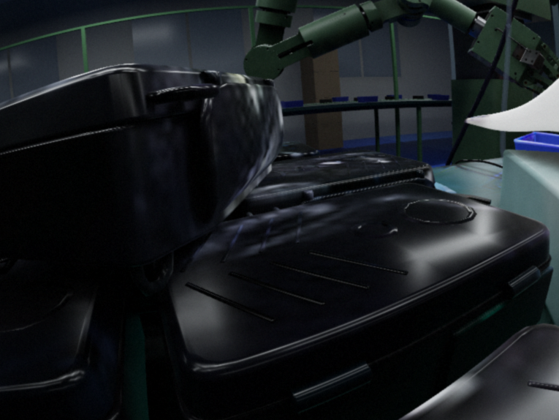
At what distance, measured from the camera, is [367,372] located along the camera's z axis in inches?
2.46

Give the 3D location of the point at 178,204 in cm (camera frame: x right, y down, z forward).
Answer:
(-2.2, -0.1, 7.7)

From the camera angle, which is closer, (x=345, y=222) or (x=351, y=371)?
(x=351, y=371)

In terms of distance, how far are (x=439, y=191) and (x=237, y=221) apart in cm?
8.4

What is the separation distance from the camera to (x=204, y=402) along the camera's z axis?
0.06m

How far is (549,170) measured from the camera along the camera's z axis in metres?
0.15

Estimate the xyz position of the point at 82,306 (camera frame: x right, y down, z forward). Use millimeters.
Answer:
(-48, 23, 76)

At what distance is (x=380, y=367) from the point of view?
2.69 inches

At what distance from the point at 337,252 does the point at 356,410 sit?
41mm

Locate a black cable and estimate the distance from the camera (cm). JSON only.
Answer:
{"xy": [489, 74], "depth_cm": 34.3}

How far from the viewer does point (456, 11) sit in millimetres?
458

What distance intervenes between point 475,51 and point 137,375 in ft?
1.97

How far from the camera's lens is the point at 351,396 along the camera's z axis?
0.07 meters

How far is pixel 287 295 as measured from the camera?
76 mm

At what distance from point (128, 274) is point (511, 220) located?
0.13 m

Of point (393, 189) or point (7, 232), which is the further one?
point (393, 189)

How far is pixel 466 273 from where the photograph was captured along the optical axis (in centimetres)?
7.6

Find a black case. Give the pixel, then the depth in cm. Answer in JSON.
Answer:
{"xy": [104, 199], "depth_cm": 5.9}
